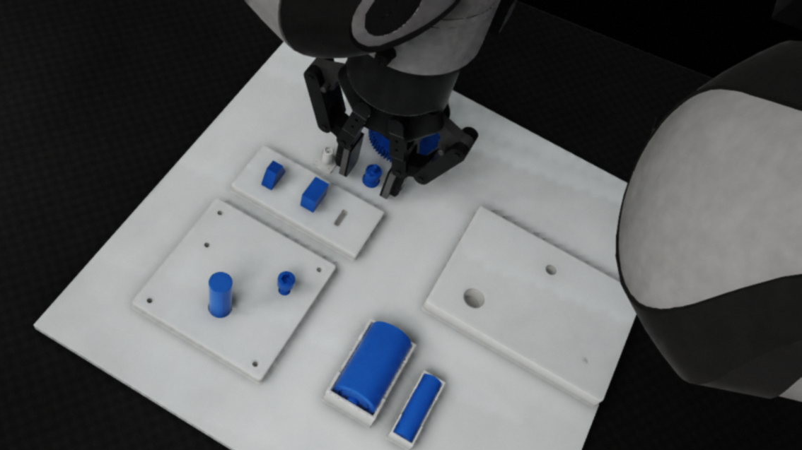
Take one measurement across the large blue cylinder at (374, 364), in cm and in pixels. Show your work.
Physical size ≈ 6.2 cm
Opposite edges: (352, 402), (397, 327)
Size in the image = √((397 - 352)² + (402 - 327)²) = 87 px
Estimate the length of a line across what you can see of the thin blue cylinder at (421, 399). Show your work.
Physical size ≈ 5.0 cm
Opposite edges: (402, 437), (433, 376)
Size in the image = √((433 - 402)² + (437 - 376)²) = 68 px
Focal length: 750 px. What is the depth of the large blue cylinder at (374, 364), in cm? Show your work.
Distance = focal length · physical size / size in the image = 750 · 6.2 / 87 = 53.4 cm
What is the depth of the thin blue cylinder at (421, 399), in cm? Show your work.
Distance = focal length · physical size / size in the image = 750 · 5.0 / 68 = 55.1 cm
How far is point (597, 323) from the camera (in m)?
0.58
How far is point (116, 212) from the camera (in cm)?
58.9
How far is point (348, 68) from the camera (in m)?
0.50
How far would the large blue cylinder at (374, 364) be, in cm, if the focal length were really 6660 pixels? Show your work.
Distance = focal length · physical size / size in the image = 6660 · 6.2 / 87 = 474.6 cm
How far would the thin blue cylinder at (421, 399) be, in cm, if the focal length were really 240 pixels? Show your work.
Distance = focal length · physical size / size in the image = 240 · 5.0 / 68 = 17.6 cm
